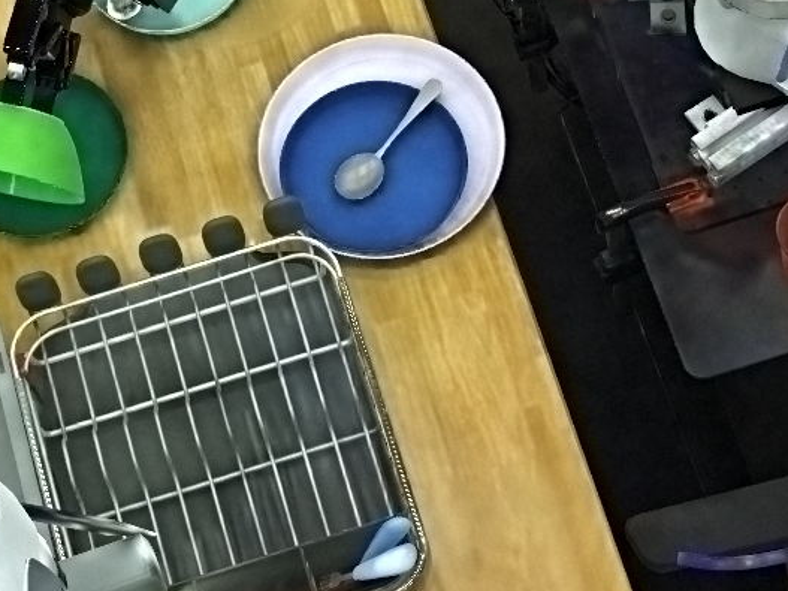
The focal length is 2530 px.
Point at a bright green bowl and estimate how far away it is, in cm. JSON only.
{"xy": [29, 136], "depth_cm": 239.8}
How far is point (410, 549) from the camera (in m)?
2.152
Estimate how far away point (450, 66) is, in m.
2.523
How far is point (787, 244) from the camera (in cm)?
238.5
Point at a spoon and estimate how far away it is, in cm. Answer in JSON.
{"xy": [361, 171], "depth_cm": 248.9}
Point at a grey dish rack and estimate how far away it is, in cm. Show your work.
Location: (151, 367)
Endpoints: (43, 497), (382, 394)
Span in the image = √((382 − 43)² + (497 − 394)²) = 354 px
True span ≈ 32.5 cm
Depth = focal length × true span ÷ span in the image = 2530 × 32.5 ÷ 354 = 232.3 cm
